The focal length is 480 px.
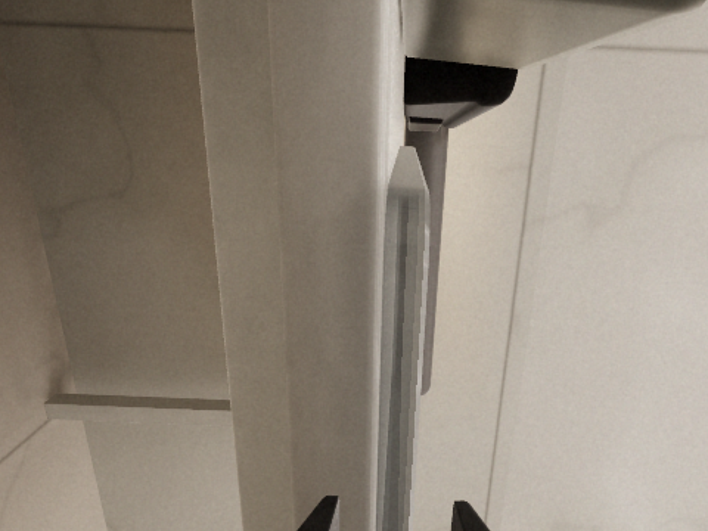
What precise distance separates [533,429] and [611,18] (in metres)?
1.08

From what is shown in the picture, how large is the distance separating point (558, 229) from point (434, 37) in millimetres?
801

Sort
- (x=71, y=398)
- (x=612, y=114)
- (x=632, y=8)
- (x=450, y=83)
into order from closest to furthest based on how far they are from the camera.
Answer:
(x=632, y=8) → (x=450, y=83) → (x=612, y=114) → (x=71, y=398)

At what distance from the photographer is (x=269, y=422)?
0.21 m

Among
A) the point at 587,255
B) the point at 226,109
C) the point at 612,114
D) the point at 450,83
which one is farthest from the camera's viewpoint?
the point at 587,255

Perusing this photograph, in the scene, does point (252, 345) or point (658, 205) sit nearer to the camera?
point (252, 345)

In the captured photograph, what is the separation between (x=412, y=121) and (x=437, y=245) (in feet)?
0.84

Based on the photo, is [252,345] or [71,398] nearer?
[252,345]

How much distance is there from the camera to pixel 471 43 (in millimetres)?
205

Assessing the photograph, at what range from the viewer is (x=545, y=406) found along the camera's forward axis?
3.374ft

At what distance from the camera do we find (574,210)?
0.90m

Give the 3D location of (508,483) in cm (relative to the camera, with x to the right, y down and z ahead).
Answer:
(37.0, 52.2, 109.8)

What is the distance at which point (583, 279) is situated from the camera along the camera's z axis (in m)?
0.94

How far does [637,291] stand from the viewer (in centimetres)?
93.0

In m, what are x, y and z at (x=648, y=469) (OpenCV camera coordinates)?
(0.694, 0.482, 1.050)

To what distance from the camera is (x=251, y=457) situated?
0.698 feet

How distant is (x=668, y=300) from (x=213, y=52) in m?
1.04

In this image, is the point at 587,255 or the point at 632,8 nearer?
the point at 632,8

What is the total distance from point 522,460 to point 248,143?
1.12 metres

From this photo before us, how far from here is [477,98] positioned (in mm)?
348

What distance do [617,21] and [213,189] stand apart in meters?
0.14

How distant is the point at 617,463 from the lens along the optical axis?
1.05m

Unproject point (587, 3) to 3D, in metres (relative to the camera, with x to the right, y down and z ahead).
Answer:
(0.058, -0.064, 0.117)
